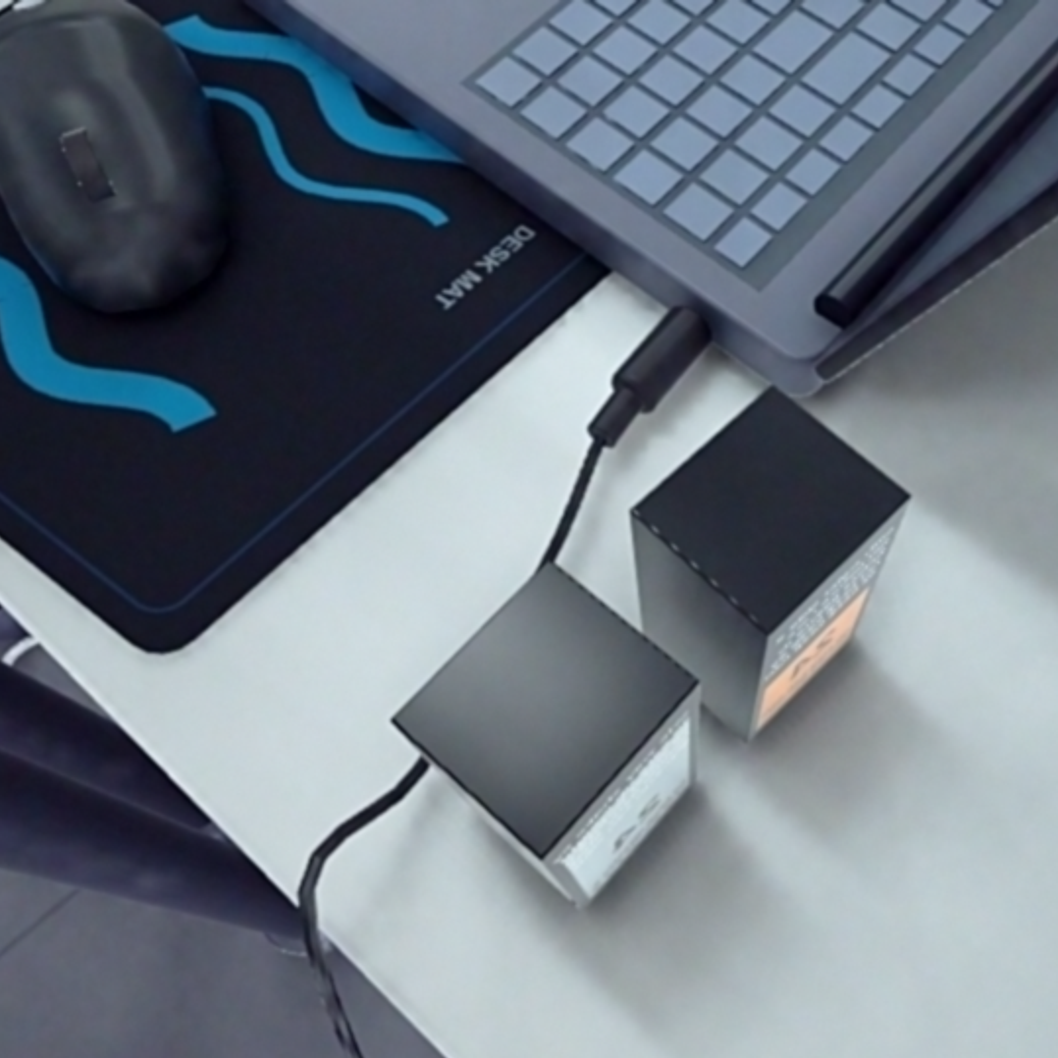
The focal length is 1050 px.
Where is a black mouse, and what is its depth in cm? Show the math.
Pixel: (110, 144)
Opposite edges: (4, 203), (204, 91)
Size in pixels = √((204 − 4)² + (203 − 91)²) = 229 px
Actual size ≈ 6.0 cm
Depth = focal length × actual size ÷ size in pixels = 1050 × 6.0 ÷ 229 = 27.5 cm
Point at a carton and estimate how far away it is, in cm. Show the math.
Pixel: (562, 735)
Opposite edges: (484, 818), (650, 640)
Size in pixels = √((650 − 484)² + (818 − 640)²) = 243 px
Actual size ≈ 3.5 cm
Depth = focal length × actual size ÷ size in pixels = 1050 × 3.5 ÷ 243 = 15.1 cm
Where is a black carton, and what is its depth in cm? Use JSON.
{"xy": [748, 556], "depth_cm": 16.5}
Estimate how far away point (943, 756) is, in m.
0.218
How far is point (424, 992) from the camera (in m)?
0.202
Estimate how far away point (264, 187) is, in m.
0.283
